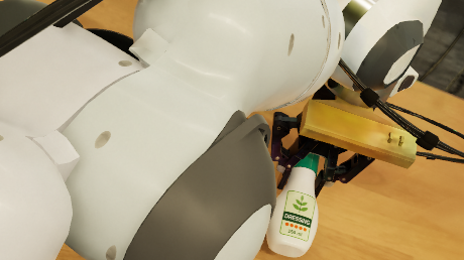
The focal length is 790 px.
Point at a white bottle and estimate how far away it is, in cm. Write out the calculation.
Pixel: (286, 241)
Endpoints: (283, 255), (310, 169)
Apparent size = sqrt((310 - 283)**2 + (255 - 169)**2) = 90 px
True size ~ 11.5 cm
Distance from the camera = focal length * true size / apparent size = 790 * 11.5 / 90 = 100.9 cm
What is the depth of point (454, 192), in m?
1.193
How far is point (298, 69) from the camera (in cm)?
51.1
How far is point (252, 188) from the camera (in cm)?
42.5
